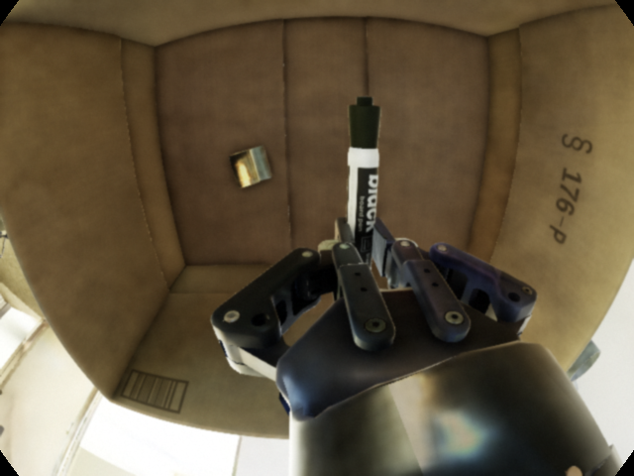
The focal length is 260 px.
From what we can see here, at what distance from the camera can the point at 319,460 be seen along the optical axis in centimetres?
3.4

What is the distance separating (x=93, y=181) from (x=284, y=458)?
1.507m

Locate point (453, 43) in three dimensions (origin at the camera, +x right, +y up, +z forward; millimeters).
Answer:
(173, 248, 238)

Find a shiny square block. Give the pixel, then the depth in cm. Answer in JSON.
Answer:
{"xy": [255, 159], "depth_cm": 31.3}

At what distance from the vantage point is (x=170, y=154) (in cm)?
31.1

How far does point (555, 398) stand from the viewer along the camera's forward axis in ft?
0.076

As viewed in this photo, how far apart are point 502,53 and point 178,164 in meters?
0.453

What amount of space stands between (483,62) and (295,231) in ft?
1.174

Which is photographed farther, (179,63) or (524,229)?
(179,63)

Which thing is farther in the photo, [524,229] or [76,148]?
[524,229]

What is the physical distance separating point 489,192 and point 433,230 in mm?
101

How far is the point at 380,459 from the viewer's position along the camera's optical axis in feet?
0.089

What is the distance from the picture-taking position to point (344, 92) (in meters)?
0.282

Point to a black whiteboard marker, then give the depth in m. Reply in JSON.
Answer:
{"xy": [359, 175], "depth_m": 0.135}

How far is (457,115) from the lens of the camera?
0.283m

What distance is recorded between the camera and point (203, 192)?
0.337m

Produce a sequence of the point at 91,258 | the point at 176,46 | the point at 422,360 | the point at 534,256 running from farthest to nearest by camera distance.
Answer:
the point at 176,46 → the point at 534,256 → the point at 91,258 → the point at 422,360

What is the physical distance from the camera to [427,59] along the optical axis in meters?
0.253

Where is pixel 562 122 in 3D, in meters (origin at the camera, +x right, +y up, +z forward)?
(0.227, 0.107, 0.150)
